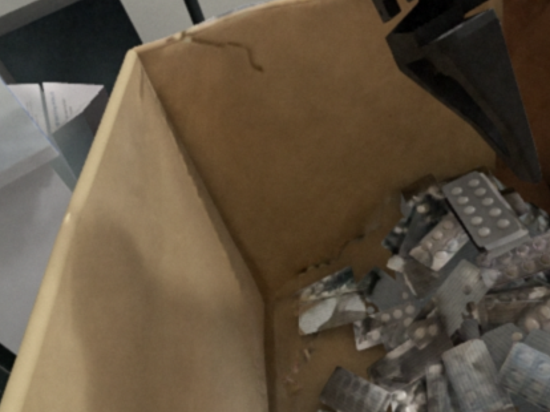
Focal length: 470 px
1. Camera-to-point (330, 138) range? Use centimeters. No need to be exact. Reply in plain English.
Roughly 42 cm.
2. Camera-to-point (323, 221) range? Use centimeters. No need to be exact. Reply in plain English.
Roughly 49 cm.
3. Camera-to-point (312, 258) range? Use centimeters. No need to be exact. Reply in plain English.
Roughly 52 cm.
4. Camera-to-point (472, 253) range? Use centimeters. No need to be exact. Reply in plain English.
Roughly 39 cm.
5. Camera-to-point (420, 198) range? Use centimeters. No need to be exact. Reply in plain English.
Roughly 44 cm.
6. Camera-to-blister pack at (445, 237) range? Use centimeters. No need to be exact. Reply in plain English.
Roughly 39 cm.
7. Estimate the distance between the camera and point (118, 85). Use centimeters. No need to be exact. Reply in plain English.
About 33 cm from the camera.
8. depth of point (525, 29)
Use centimeters. No need to be exact. Reply in plain English.
Close to 35 cm.
